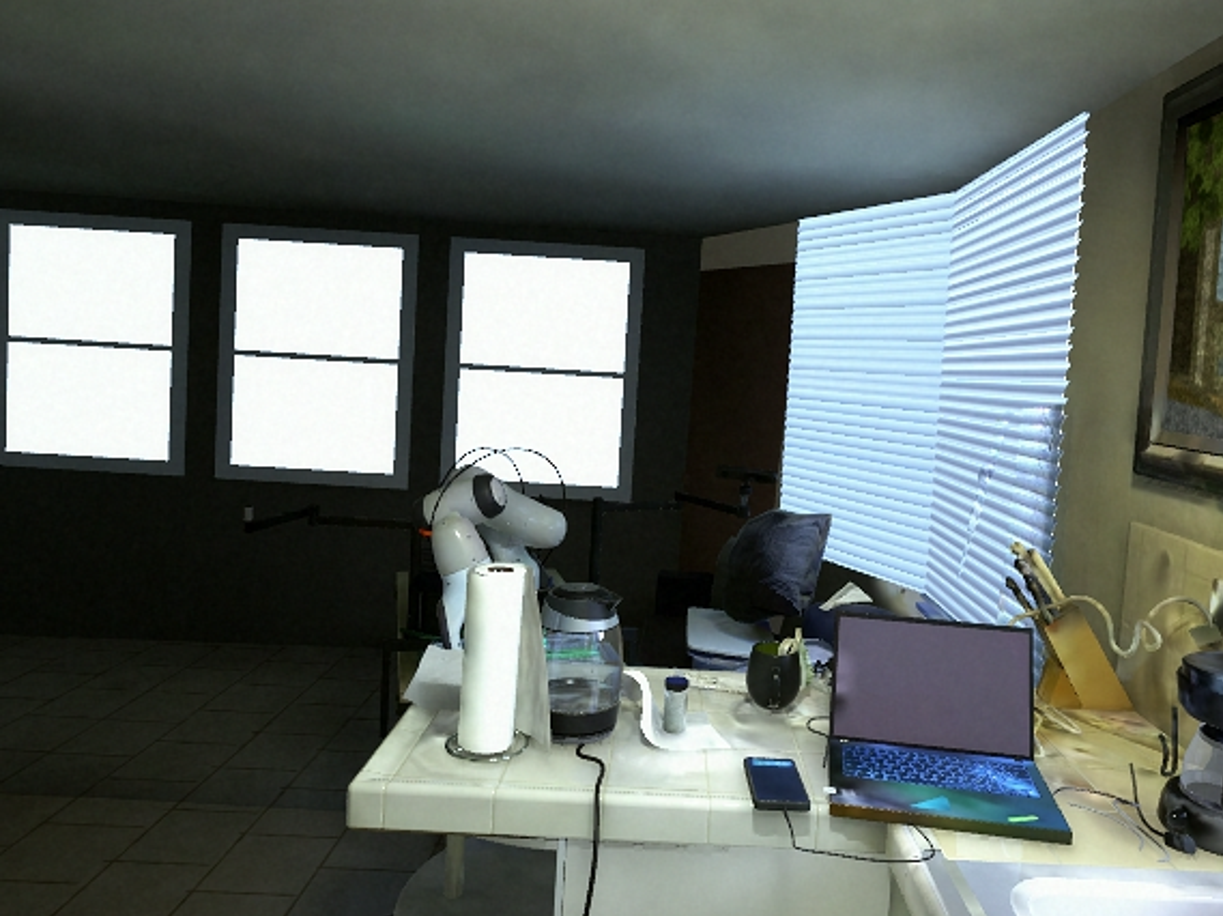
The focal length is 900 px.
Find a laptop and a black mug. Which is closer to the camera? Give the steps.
Laptop: at (910, 751), depth: about 145.3 cm
Black mug: at (781, 682), depth: about 162.3 cm
Depths: 145.3 < 162.3
Answer: laptop
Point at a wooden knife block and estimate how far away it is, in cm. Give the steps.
Location: (1073, 674)
Edge pixels: (1036, 689), (1104, 652)
Size in the image = sqrt((1104 - 1036)^2 + (689 - 652)^2) = 77 px
True size: about 15.7 cm
Depth = focal length * true size / size in the image = 900 * 15.7 / 77 = 183.5 cm
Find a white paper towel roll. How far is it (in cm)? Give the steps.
Location: (506, 671)
Edge pixels: (504, 563), (504, 750)
Size in the image = 750 - 563 = 187 px
True size: about 28.7 cm
Depth = focal length * true size / size in the image = 900 * 28.7 / 187 = 138.1 cm
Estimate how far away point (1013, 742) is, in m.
1.45
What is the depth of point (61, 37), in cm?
202.5
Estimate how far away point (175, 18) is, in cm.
185.6
